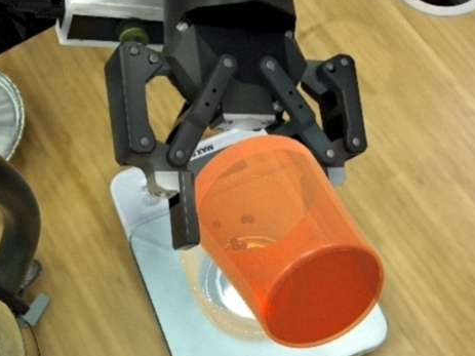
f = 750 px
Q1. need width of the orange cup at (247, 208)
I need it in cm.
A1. 6.4

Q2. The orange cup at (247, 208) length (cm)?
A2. 10.5

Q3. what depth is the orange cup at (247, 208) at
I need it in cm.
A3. 34.3

